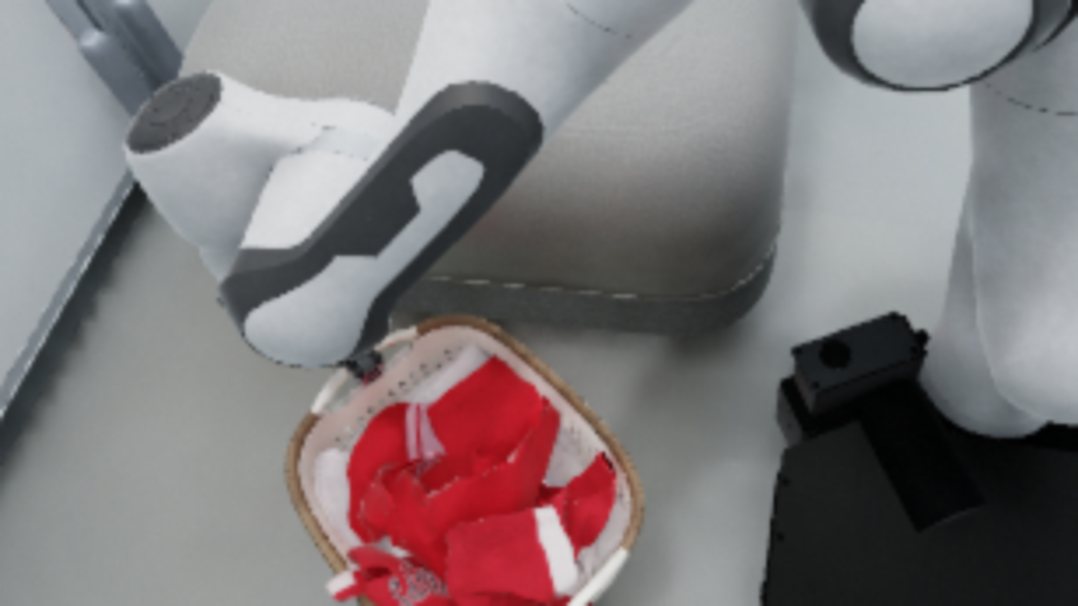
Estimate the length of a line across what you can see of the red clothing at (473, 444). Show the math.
True span ≈ 20.0 cm
Edges: (358, 538), (538, 393)
Span in pixels = √((538 − 358)² + (538 − 393)²) = 231 px
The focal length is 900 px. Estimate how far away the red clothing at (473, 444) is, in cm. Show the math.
Distance = focal length × true span ÷ span in pixels = 900 × 20.0 ÷ 231 = 77.9 cm
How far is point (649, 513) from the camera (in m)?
0.882
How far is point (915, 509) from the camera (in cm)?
73.0
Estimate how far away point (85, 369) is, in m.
1.033
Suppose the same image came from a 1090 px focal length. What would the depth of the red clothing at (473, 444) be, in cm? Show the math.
Distance = focal length × true span ÷ span in pixels = 1090 × 20.0 ÷ 231 = 94.4 cm
